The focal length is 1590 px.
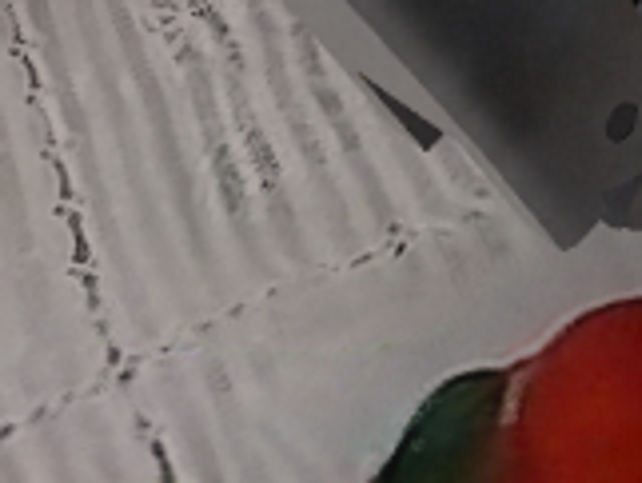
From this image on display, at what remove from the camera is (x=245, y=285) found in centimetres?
30.1

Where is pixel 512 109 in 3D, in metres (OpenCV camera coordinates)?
(0.020, -0.014, 0.165)

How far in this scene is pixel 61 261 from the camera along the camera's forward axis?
0.32 m

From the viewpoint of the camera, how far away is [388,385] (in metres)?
0.28

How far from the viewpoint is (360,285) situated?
0.29m

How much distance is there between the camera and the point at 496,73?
0.529ft

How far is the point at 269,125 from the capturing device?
0.32m

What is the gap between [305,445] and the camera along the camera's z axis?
0.28 meters

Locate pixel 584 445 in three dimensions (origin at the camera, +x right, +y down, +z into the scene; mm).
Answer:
(44, 35, 265)

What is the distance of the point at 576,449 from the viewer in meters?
0.27

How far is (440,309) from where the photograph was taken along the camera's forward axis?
0.28 metres

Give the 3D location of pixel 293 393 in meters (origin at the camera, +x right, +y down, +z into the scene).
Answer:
(-0.005, 0.027, 0.288)
